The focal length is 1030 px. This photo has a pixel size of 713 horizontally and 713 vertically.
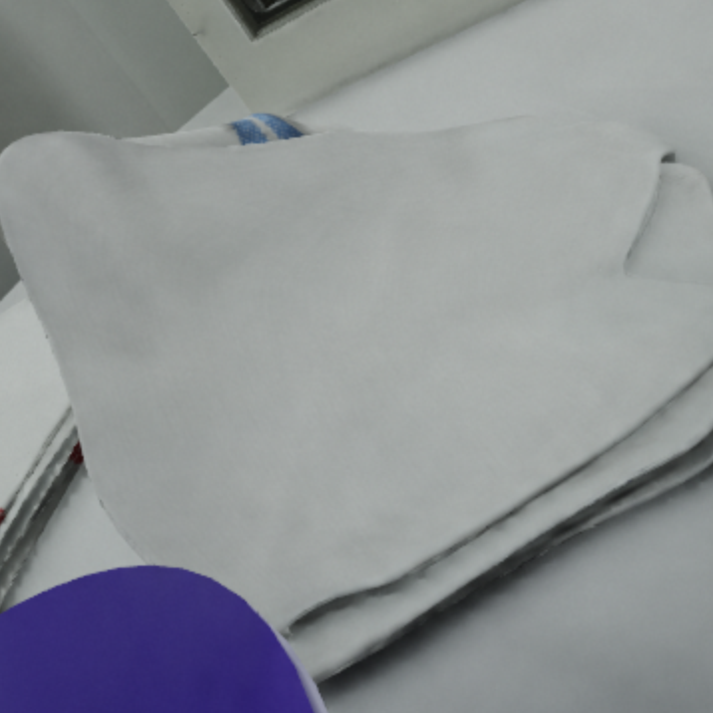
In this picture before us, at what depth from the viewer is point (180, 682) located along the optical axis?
0.456 ft

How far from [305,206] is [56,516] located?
168 mm

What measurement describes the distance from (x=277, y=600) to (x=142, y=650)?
84 millimetres

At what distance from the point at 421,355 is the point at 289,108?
0.372 m

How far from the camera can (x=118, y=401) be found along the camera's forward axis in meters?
0.240

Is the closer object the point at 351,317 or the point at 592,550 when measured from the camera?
the point at 592,550

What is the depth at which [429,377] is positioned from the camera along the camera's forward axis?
0.817 ft

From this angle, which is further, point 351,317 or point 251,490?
point 351,317

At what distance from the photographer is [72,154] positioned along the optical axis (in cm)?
24.7

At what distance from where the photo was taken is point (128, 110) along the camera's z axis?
3.521 ft

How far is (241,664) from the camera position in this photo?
120mm

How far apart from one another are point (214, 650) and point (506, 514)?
10.4cm

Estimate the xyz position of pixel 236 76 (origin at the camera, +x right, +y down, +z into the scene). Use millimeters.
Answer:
(-69, -161, 591)

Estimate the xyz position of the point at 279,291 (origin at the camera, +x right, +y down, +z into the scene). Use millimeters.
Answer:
(-20, -16, 262)

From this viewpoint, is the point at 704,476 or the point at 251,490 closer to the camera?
the point at 704,476

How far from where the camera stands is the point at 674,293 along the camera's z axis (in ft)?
0.799

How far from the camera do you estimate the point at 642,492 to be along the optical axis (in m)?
0.210
